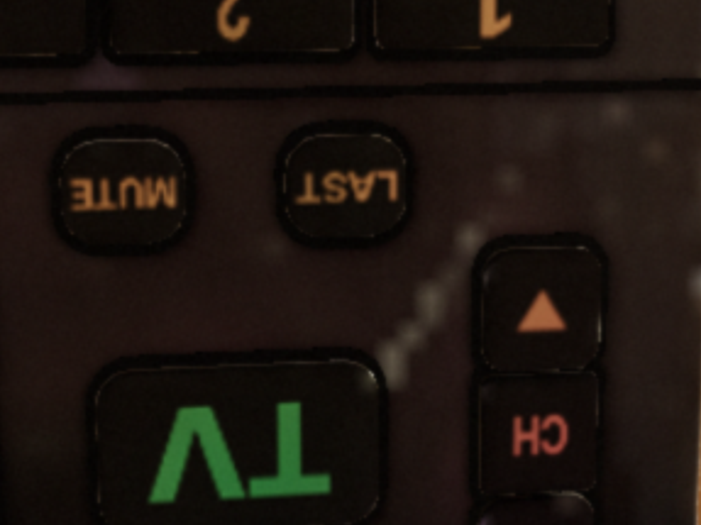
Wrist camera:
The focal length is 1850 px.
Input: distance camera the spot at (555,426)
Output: 10.1 centimeters
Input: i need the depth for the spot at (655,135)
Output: 10.0 centimeters
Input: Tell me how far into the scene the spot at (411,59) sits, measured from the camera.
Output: 9.7 centimeters
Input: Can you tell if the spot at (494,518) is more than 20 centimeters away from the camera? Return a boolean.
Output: False
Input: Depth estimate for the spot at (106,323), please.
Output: 9.7 centimeters
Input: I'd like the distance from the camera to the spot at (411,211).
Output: 9.8 centimeters
